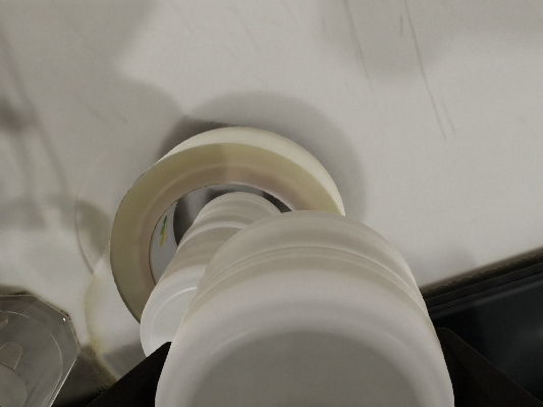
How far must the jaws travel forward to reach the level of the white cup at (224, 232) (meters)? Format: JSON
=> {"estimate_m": 0.113}
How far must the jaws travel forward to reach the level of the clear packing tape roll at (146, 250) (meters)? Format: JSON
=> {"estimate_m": 0.124}
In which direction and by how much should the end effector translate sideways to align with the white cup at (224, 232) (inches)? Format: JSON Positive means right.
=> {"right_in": -1.5}
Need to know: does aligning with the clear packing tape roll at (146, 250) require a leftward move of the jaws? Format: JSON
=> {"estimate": true}
